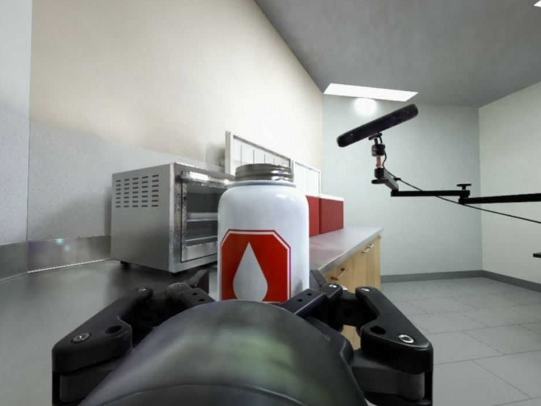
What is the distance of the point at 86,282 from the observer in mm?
553

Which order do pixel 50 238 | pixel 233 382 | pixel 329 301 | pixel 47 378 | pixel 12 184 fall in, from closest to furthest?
pixel 233 382 → pixel 329 301 → pixel 47 378 → pixel 12 184 → pixel 50 238

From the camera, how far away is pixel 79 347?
0.248 ft

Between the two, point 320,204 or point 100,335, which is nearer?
point 100,335

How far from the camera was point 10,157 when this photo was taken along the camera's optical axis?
59.6cm

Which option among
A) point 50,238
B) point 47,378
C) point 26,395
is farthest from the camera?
point 50,238

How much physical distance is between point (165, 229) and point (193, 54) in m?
1.05

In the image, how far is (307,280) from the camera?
0.19 metres

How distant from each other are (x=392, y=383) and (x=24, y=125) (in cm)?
100.3

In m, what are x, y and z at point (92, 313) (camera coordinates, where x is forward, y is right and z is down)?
(0.388, -0.328, 0.204)

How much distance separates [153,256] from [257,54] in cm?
167.9

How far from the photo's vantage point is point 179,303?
112 millimetres

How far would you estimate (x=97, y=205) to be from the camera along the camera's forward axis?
30.93 inches

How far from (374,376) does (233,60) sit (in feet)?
5.63

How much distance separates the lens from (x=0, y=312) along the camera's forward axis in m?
0.39

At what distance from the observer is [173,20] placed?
1.07 meters

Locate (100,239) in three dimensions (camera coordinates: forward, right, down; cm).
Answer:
(78.4, -62.9, 13.8)

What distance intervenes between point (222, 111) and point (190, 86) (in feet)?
0.76

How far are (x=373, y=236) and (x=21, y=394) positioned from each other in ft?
6.16

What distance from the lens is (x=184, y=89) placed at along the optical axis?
1.11m

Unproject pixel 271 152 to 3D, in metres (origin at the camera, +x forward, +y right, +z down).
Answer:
(1.592, 0.009, -0.380)

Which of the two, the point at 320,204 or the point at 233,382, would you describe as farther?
the point at 320,204

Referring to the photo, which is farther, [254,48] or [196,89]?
[254,48]
